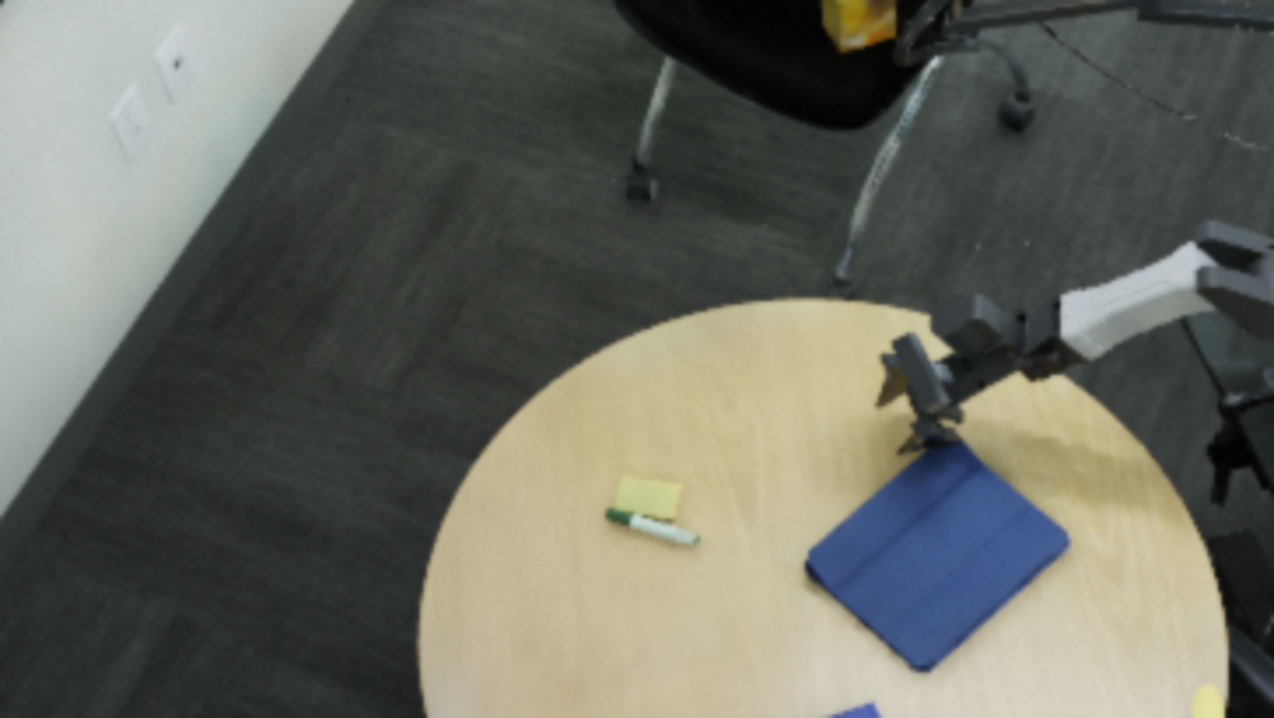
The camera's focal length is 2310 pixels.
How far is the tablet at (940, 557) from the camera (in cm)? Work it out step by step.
Physical size ≈ 19.5 cm
Endpoints: (880, 490), (992, 616)
Apparent size = √((992 − 880)² + (616 − 490)²) = 169 px
Depth = focal length × physical size ÷ apparent size = 2310 × 19.5 ÷ 169 = 266.5 cm
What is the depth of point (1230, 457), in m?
2.813
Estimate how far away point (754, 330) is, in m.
2.999
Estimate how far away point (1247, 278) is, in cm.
247.5
